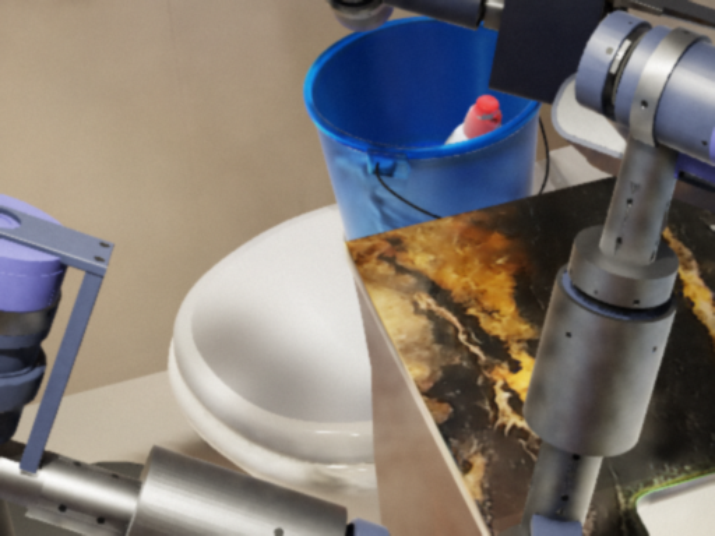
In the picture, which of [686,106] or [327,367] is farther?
[327,367]

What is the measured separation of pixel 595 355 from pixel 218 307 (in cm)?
116.7

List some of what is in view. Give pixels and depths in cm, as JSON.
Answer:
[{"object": "red bottle cap", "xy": [475, 123], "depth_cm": 207.4}]

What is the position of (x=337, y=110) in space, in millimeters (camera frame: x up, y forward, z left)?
(178, 2247, 23)

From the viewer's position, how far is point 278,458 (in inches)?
83.50

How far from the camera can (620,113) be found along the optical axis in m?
1.08

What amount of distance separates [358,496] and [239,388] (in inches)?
6.83

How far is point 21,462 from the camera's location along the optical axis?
113.7 cm

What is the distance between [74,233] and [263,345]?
3.568 ft

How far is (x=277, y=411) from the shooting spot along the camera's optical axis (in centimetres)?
212.0

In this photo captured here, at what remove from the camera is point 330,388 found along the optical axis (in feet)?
7.03

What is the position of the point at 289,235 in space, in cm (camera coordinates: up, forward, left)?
(3.9, 235.5, 8.0)

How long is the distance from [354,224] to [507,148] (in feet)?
0.67

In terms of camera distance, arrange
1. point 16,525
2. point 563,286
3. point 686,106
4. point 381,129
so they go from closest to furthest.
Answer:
point 686,106 → point 563,286 → point 16,525 → point 381,129

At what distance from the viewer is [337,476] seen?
82.83 inches

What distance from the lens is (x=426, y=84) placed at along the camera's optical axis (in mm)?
2296

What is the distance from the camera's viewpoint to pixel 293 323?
2.23 meters

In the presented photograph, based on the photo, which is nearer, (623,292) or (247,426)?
(623,292)
